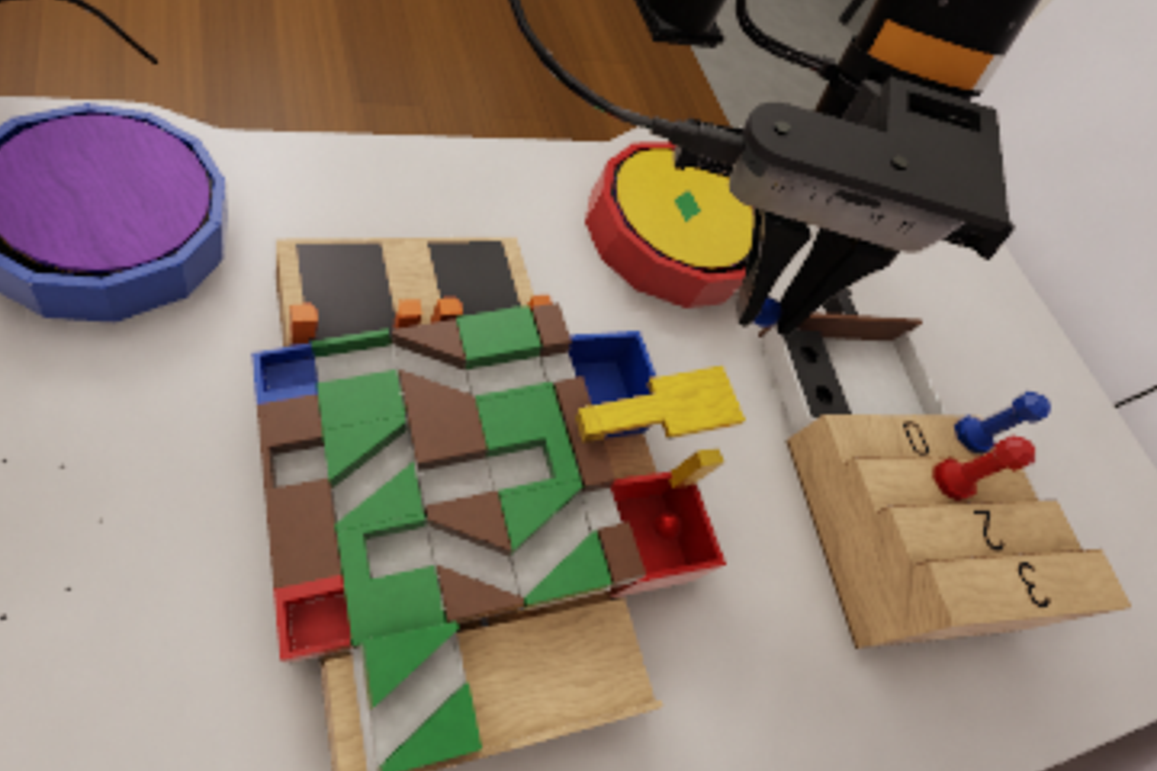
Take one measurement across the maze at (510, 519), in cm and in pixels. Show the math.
Actual span ≈ 31.9 cm
Endpoints: (484, 237), (531, 745)
Apparent span = √((531 - 484)² + (745 - 237)²) = 510 px
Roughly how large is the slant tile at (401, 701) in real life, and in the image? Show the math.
Actual span ≈ 5.3 cm
Endpoints: (360, 710), (468, 689)
Apparent span = √((468 - 360)² + (710 - 689)²) = 110 px
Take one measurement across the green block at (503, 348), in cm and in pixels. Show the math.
Actual span ≈ 5.1 cm
Endpoints: (497, 312), (511, 394)
Apparent span = √((511 - 497)² + (394 - 312)²) = 83 px
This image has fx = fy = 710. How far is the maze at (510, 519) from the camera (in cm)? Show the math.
Distance = focal length · actual span / apparent span = 710 · 31.9 / 510 = 44.4 cm
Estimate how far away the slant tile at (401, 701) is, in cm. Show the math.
Distance = focal length · actual span / apparent span = 710 · 5.3 / 110 = 34.2 cm
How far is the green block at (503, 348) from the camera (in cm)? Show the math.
Distance = focal length · actual span / apparent span = 710 · 5.1 / 83 = 43.6 cm
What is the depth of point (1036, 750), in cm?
48.0
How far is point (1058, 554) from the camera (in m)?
0.456
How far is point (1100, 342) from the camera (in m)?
0.689
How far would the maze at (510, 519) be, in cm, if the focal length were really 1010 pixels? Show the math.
Distance = focal length · actual span / apparent span = 1010 · 31.9 / 510 = 63.2 cm
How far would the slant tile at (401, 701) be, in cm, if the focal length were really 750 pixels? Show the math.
Distance = focal length · actual span / apparent span = 750 · 5.3 / 110 = 36.1 cm
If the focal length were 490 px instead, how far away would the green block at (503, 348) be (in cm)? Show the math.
Distance = focal length · actual span / apparent span = 490 · 5.1 / 83 = 30.1 cm
